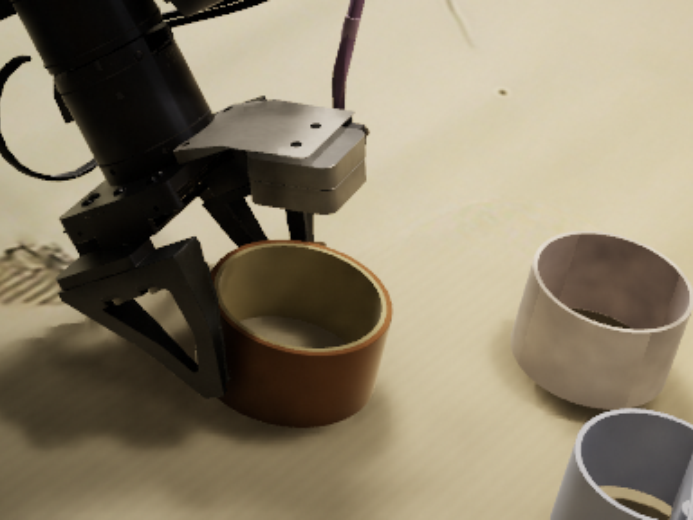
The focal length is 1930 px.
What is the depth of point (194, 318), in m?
0.839
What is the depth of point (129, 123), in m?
0.845
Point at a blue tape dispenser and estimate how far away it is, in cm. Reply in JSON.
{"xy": [656, 457], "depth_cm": 86.6}
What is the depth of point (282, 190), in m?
0.824
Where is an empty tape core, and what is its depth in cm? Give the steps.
Location: (572, 277)
Endpoints: (523, 294), (678, 346)
Size in the image = √((678 - 523)² + (346 - 294)²) = 163 px
Physical size ≈ 7.8 cm
Depth = focal length × physical size / size in the image = 1930 × 7.8 / 163 = 92.4 cm
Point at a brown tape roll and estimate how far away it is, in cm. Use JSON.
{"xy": [305, 394], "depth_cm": 86.6}
